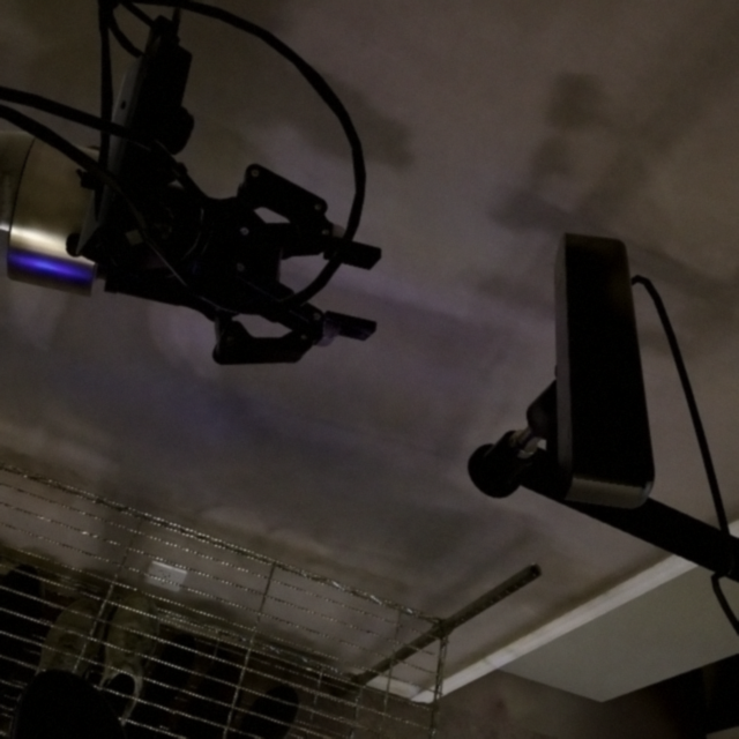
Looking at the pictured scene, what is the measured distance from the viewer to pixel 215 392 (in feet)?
3.290

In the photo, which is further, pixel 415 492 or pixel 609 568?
pixel 609 568

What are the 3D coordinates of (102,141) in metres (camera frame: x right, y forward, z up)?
(-0.134, 0.367, 0.114)

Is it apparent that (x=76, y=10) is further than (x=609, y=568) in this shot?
No

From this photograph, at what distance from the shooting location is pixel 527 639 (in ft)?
4.657

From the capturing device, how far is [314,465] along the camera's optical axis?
1.104 meters

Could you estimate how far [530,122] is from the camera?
62.9cm

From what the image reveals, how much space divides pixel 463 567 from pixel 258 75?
2.983 ft

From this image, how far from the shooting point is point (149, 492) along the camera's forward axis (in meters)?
1.255

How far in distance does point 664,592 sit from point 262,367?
3.340 feet

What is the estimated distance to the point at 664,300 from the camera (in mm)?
751

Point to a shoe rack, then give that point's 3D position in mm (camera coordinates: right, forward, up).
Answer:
[521,581], at (230, 1112, -321)

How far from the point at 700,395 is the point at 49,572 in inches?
51.95

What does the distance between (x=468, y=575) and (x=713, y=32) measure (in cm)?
96.7

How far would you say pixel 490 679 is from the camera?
193.4cm

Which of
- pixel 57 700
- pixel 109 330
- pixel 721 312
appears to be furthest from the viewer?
pixel 109 330

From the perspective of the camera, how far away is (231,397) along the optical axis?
1007 millimetres

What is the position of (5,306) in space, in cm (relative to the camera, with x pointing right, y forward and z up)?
(-46.5, 93.7, 8.0)
